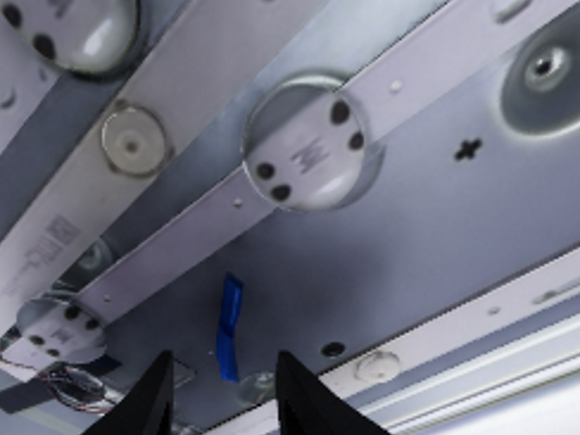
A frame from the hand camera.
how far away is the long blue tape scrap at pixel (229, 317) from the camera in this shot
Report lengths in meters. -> Approx. 0.114 m.
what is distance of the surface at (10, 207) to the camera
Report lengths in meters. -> Approx. 0.090 m.
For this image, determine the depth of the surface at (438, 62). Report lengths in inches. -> Approx. 3.6 in.
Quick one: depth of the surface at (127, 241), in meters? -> Approx. 0.100 m.
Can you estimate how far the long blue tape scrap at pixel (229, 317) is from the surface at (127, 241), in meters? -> Approx. 0.038 m.
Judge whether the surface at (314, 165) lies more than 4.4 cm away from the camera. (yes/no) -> Yes.
